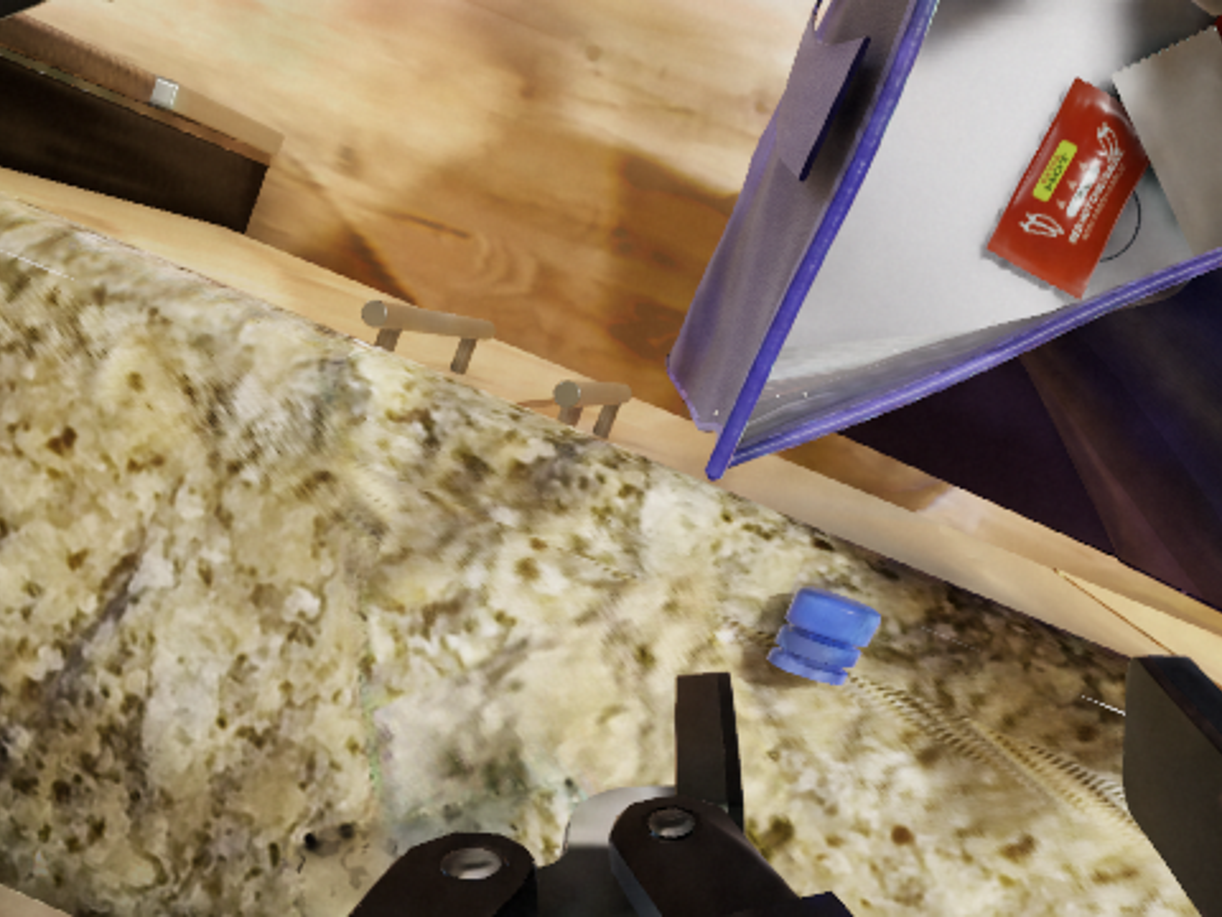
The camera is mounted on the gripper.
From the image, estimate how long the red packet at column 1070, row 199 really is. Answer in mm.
79
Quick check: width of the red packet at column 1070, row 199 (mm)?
43
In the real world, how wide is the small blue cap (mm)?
22
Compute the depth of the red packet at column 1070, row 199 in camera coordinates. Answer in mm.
518
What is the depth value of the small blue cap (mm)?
330
